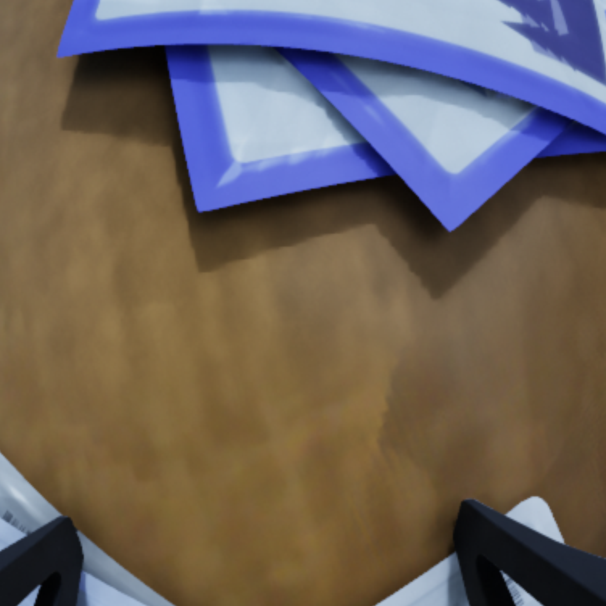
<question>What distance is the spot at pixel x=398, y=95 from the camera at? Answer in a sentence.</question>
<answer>The range from the camera to the spot at pixel x=398, y=95 is 0.098 metres.</answer>
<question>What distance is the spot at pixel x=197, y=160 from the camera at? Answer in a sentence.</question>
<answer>The range from the camera to the spot at pixel x=197, y=160 is 0.097 metres.</answer>
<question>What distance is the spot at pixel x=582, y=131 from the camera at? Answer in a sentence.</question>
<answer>The range from the camera to the spot at pixel x=582, y=131 is 0.105 metres.</answer>
